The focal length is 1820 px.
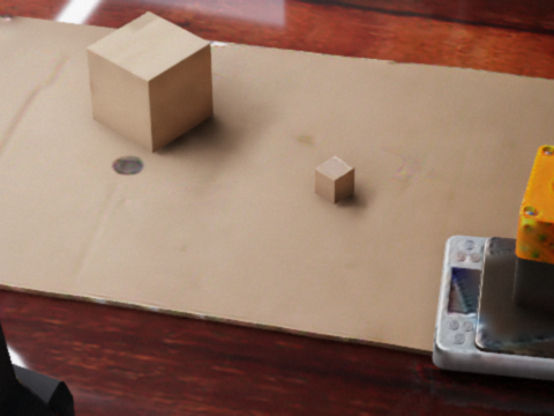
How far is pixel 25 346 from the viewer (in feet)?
3.555

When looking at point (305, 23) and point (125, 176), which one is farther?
point (305, 23)

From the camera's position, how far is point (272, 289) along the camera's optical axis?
1.118 metres

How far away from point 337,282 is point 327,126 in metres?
0.161

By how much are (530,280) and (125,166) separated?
302 mm

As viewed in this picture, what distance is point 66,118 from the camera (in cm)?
125.7

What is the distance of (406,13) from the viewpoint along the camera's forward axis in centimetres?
136.4

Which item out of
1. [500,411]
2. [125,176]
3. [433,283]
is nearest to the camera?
[500,411]

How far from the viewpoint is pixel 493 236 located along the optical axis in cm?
115.6

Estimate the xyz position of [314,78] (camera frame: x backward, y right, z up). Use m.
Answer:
(-1.292, 0.027, 0.092)

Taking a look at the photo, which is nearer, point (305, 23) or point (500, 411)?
point (500, 411)

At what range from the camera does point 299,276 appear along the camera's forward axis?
112.7cm

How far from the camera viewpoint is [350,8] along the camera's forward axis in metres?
1.370

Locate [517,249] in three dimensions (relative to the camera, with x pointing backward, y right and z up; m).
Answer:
(-1.045, 0.138, -0.023)

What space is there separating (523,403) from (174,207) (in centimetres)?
27.1

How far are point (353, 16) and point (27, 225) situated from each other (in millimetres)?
330

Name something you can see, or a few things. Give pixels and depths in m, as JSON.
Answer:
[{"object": "tiny wooden block", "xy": [337, 185], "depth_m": 1.173}, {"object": "digital scale", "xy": [479, 335], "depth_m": 1.053}, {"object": "large wooden block", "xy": [133, 74], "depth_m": 1.195}]

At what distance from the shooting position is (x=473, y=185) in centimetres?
119.6
